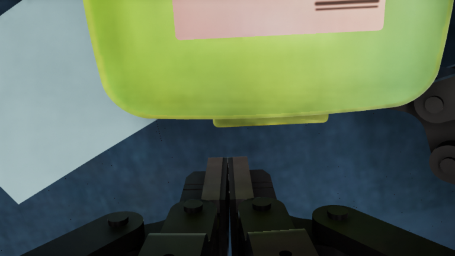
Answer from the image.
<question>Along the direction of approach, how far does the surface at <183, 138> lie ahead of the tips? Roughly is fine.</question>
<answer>5 cm along the approach axis.</answer>
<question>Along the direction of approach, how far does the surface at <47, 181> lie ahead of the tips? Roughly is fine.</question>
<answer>5 cm along the approach axis.</answer>
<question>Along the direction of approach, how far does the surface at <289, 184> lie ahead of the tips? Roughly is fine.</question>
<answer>5 cm along the approach axis.</answer>
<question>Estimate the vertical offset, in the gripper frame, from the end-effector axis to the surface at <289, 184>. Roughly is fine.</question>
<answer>It's 2 cm down in the gripper's frame.</answer>
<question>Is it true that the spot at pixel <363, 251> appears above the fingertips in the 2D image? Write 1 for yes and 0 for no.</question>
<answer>0.</answer>
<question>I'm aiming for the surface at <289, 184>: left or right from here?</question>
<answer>Should be right.</answer>
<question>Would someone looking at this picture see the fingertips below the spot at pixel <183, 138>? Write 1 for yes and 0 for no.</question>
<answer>1.</answer>
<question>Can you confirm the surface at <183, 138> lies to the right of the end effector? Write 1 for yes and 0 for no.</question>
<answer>0</answer>
